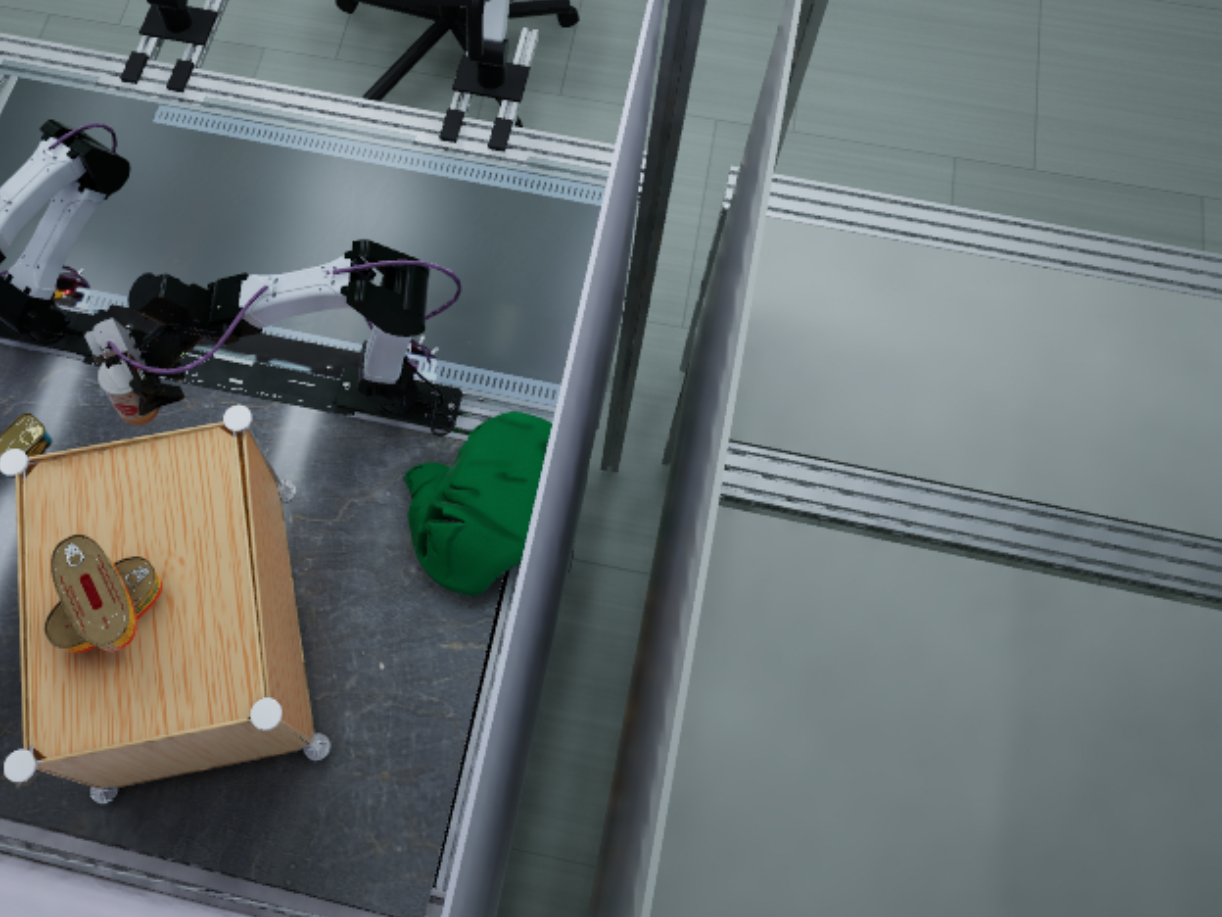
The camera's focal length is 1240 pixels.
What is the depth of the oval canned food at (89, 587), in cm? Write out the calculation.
Real size ≈ 15.7 cm
Edges: (65, 539), (120, 650)
Apparent size = sqrt((120 - 65)^2 + (650 - 539)^2) = 124 px
Depth = focal length * real size / apparent size = 1240 * 15.7 / 124 = 157.0 cm
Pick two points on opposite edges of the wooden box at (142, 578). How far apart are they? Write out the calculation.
Real size ≈ 47.4 cm
Edges: (123, 439), (170, 777)
Apparent size = sqrt((170 - 123)^2 + (777 - 439)^2) = 341 px
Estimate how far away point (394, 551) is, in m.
1.923
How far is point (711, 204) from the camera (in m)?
3.056
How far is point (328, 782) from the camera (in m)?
1.784
